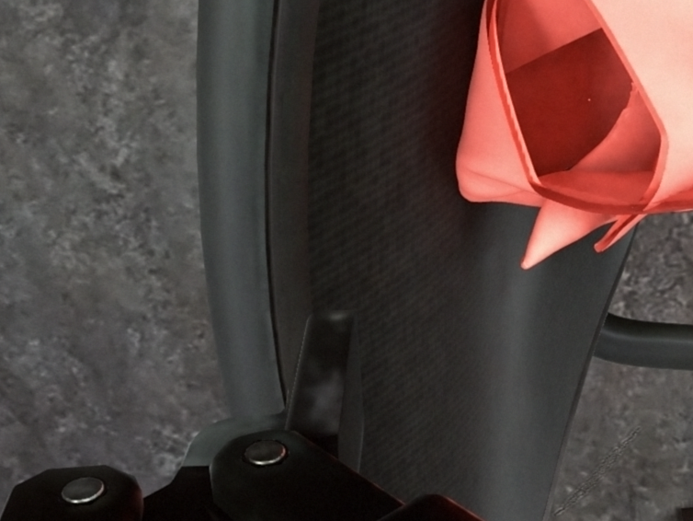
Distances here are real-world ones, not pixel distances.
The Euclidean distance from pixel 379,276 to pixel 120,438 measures 4.7 feet.
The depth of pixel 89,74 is 4.3 feet.
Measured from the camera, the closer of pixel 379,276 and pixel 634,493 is pixel 379,276.
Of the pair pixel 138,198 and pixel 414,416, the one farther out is pixel 138,198.
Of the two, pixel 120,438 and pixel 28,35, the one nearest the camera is pixel 28,35.
